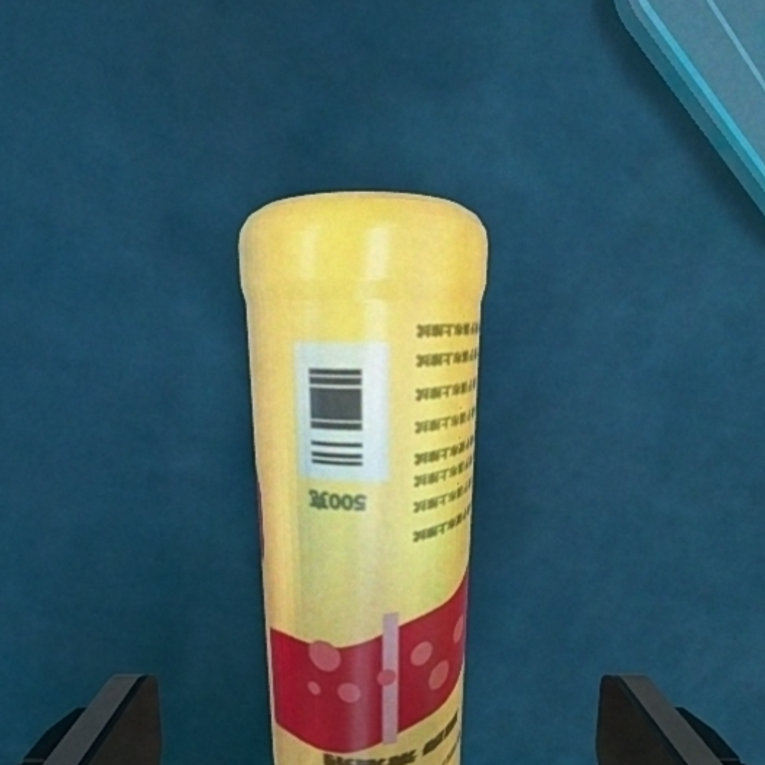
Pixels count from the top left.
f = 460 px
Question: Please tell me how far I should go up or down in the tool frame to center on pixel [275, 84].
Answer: 5.7 in up

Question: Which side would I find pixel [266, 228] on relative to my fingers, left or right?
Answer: left

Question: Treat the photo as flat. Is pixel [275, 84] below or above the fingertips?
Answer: above

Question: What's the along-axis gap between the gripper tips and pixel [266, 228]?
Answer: 0.4 in

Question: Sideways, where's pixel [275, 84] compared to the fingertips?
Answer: 1.1 in left

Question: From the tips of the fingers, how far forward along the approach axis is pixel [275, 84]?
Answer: 2.3 in

